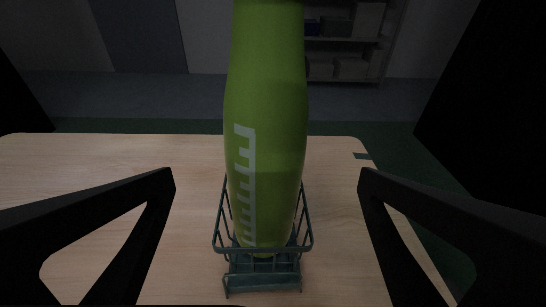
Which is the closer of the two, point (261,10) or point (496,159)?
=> Point (261,10)
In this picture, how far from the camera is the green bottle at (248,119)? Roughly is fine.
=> 14 centimeters
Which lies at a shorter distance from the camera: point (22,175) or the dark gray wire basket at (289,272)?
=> The dark gray wire basket at (289,272)
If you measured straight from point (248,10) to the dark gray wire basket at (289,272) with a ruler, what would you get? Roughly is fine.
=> 22 centimeters
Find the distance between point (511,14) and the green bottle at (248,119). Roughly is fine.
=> 173 centimeters
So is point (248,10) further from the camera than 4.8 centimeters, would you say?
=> Yes
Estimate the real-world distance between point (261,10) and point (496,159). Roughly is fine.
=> 160 centimeters
